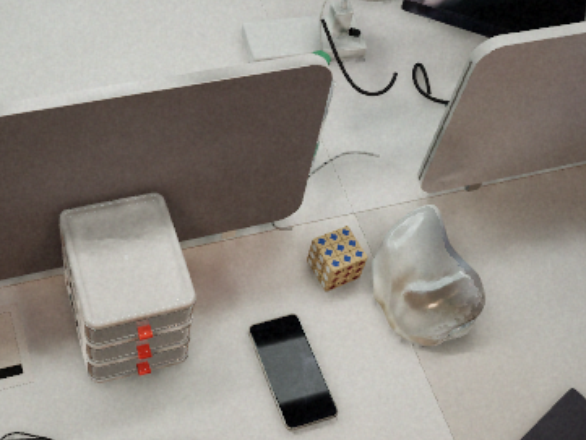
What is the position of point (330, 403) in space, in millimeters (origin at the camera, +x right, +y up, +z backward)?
(49, -240, -1247)

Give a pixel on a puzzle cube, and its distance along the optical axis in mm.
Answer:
(323, 257), 1314 mm

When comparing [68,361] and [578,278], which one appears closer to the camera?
[68,361]

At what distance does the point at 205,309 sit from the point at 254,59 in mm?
453

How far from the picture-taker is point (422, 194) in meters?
1.475

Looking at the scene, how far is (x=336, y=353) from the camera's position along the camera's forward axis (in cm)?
130.0

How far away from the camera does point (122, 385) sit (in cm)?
122.9

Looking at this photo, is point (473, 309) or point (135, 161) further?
point (473, 309)

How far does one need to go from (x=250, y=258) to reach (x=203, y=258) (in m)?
0.067

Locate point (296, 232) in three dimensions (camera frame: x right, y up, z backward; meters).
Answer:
(0.005, -0.019, -1.400)

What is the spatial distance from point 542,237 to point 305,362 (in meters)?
0.442

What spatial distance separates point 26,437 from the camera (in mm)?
1173

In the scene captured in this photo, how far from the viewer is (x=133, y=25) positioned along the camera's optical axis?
1584mm

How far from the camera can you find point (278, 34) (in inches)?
62.09

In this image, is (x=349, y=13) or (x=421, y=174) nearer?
(x=421, y=174)

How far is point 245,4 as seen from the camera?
1.650m

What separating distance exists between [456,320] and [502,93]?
0.311m

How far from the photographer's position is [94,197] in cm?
118.4
